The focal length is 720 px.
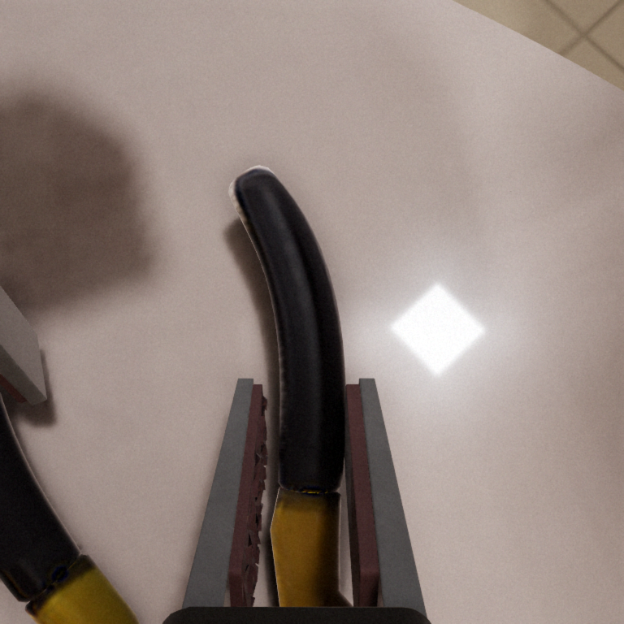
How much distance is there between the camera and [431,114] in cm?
20.3

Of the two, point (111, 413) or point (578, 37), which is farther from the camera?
point (578, 37)

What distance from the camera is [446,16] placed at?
209 millimetres

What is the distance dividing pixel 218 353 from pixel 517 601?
0.10m

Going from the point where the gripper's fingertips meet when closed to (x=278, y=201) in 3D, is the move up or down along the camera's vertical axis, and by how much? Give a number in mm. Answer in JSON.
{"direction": "up", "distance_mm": 50}

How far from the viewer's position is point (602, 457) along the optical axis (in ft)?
0.60

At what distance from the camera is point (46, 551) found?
15.5cm

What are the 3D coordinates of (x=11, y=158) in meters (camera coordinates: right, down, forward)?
(-0.083, -0.042, 0.201)

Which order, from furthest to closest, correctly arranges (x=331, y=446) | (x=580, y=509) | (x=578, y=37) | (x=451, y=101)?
(x=578, y=37), (x=451, y=101), (x=580, y=509), (x=331, y=446)

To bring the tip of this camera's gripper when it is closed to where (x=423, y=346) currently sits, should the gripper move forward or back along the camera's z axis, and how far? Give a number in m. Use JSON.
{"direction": "forward", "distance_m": 0.024}

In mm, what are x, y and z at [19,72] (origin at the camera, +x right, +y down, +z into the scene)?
(-83, -68, 206)

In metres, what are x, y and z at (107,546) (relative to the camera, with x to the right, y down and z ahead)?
(-0.050, 0.058, 0.179)

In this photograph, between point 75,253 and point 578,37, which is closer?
point 75,253

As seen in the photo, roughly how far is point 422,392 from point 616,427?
5.0 cm

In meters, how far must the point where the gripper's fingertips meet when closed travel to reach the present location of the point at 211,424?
0.03

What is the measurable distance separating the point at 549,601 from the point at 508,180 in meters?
0.11

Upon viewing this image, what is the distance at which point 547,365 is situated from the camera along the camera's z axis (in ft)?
0.61

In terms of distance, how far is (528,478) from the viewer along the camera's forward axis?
0.18 metres

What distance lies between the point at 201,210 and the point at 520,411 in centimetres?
10.0

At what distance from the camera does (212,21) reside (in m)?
0.21

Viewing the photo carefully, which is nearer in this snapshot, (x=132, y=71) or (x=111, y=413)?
(x=111, y=413)

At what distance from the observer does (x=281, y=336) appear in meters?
0.17

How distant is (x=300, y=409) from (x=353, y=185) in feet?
0.23

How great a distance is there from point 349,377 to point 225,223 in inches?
2.11

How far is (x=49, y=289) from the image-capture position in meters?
0.19

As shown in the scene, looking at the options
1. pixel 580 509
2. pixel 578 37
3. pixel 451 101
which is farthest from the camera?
pixel 578 37

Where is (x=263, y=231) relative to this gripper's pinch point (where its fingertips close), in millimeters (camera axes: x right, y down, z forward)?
(-10, -43, 4)
